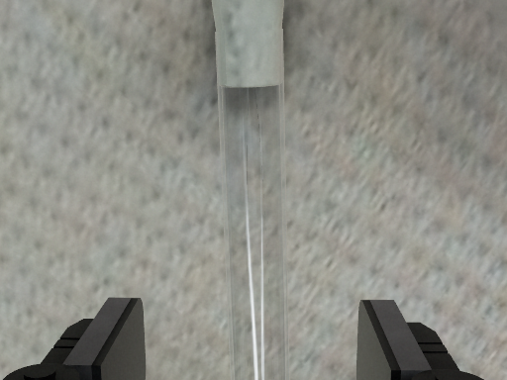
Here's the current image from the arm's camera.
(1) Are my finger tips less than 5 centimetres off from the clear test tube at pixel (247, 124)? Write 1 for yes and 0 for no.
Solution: 0
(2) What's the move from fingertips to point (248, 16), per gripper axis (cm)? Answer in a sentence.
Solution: Move 0.2 centimetres to the left, 7.0 centimetres up and 5.2 centimetres forward.
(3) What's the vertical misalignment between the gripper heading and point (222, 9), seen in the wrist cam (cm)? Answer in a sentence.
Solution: Nudge it 7.2 centimetres up.
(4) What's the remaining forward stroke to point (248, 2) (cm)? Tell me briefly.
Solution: Close to 5.2 centimetres.
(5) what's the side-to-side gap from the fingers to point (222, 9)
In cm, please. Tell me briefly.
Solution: About 0.9 centimetres to the left.
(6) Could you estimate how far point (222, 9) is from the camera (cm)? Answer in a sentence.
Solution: The camera is 18.5 centimetres from point (222, 9).
